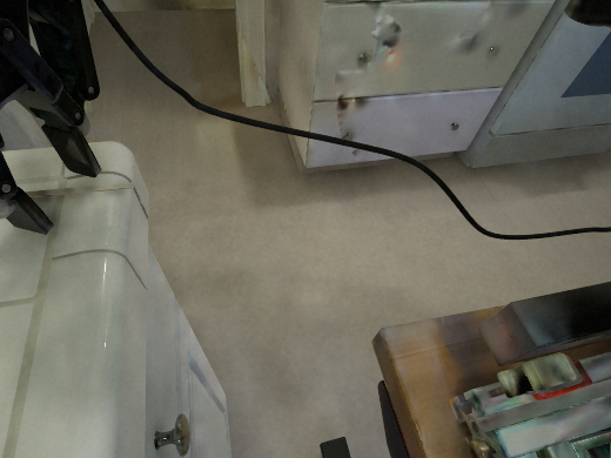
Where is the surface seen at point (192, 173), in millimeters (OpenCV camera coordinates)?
(-493, -240, 1530)

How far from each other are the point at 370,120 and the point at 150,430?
1.27 m

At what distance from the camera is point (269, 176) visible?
155.7cm

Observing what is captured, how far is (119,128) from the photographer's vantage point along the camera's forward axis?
166.0cm

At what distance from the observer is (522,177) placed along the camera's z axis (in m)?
1.69

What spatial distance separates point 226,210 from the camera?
56.01 inches

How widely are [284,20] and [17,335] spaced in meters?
1.56

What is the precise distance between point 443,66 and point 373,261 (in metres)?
0.72

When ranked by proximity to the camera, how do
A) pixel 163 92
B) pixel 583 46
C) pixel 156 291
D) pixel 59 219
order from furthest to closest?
pixel 163 92, pixel 583 46, pixel 156 291, pixel 59 219

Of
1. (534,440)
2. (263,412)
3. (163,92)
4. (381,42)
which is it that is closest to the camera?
(534,440)

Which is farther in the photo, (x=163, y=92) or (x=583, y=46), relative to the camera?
(x=163, y=92)

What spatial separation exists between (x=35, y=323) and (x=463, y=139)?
1.66 metres

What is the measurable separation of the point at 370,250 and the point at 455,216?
435 millimetres

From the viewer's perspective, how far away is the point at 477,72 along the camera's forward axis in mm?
1285

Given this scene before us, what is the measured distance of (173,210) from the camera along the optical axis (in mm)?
1400

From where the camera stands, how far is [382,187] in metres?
1.58

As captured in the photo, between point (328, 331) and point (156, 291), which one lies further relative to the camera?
point (328, 331)

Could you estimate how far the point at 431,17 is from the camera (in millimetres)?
1081

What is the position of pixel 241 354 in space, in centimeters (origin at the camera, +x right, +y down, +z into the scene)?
(-20.2, 39.6, 108.7)

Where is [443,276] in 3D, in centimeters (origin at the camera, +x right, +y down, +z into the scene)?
(52.3, 18.2, 132.4)

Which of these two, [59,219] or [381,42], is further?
[381,42]

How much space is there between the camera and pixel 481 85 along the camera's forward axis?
133.6 centimetres

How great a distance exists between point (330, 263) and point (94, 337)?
3.782 feet
